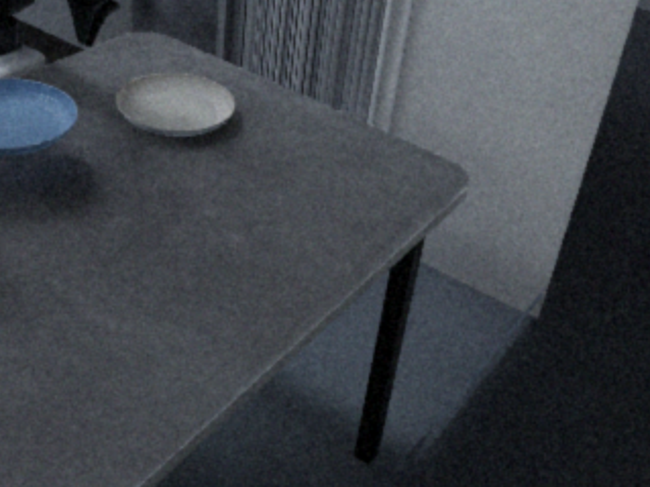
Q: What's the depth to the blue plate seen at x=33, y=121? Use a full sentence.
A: From where the picture was taken, the blue plate seen at x=33, y=121 is about 1.49 m away.
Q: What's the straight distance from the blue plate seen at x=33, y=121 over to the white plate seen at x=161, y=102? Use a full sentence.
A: Going straight from the blue plate seen at x=33, y=121 to the white plate seen at x=161, y=102 covers 0.28 m.
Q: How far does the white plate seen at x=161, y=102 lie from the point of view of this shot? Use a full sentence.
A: The range from the camera to the white plate seen at x=161, y=102 is 1.71 m.
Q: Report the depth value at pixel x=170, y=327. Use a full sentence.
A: Measured from the camera, pixel x=170, y=327 is 1.27 m away.
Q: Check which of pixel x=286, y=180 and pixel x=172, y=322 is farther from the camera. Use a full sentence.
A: Comparing how far pixel x=286, y=180 and pixel x=172, y=322 are from the camera, the farther is pixel x=286, y=180.
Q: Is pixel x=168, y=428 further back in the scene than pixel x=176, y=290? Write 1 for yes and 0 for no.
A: 0
